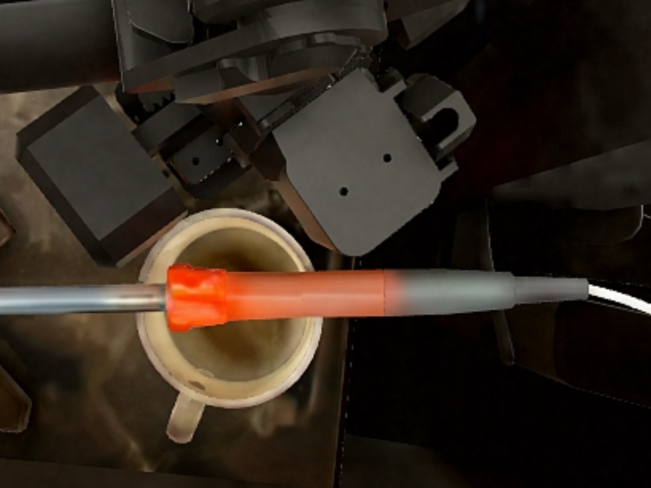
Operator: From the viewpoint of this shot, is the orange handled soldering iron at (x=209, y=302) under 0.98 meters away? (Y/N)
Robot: Y
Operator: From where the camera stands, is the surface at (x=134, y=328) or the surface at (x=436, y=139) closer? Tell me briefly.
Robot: It's the surface at (x=436, y=139).
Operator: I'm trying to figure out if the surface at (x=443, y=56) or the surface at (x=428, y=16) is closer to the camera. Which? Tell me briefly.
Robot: Closer: the surface at (x=428, y=16)
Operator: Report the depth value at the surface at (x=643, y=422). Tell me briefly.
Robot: 1.162 meters or so.
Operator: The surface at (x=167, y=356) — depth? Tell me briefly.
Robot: Around 0.453 meters.
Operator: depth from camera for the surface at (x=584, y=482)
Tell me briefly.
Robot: Roughly 1.303 meters.
